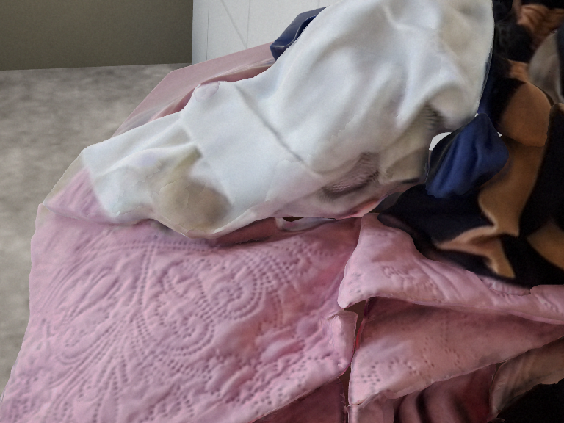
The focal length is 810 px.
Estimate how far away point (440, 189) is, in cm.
44.9
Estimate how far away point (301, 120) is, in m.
0.478
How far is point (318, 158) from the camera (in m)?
0.457
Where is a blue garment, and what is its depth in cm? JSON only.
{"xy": [483, 159], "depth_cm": 43.1}
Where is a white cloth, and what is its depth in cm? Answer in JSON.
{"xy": [363, 125], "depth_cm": 44.8}
